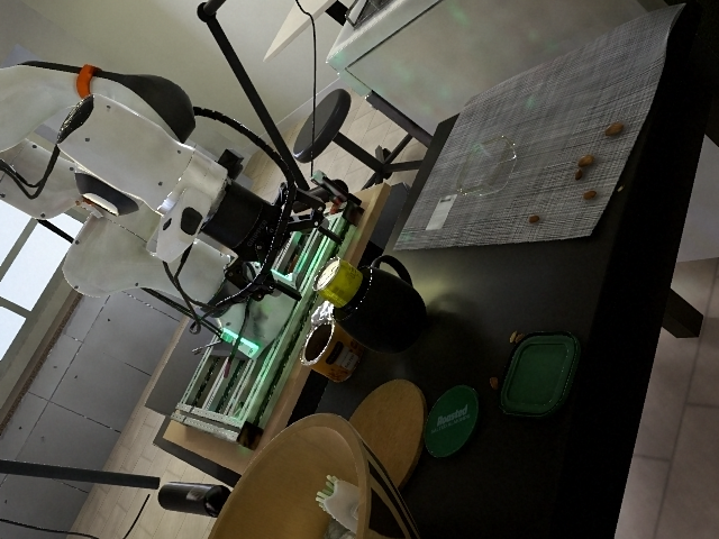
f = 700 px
Measured from the camera, the farther of the clear container near (480, 167) and the green square lid near (547, 367) is the clear container.
The estimated distance from the surface at (655, 383) to the clear container near (480, 167) is 792 mm.
Comparing the black mug near (380, 314) and the surface at (655, 383), the more distant object is the surface at (655, 383).
From the camera's viewpoint, the farther of the grey placemat near (546, 101) and the green disc near (462, 418) is the grey placemat.
The camera sees the surface at (76, 469) at a depth of 1414 mm.
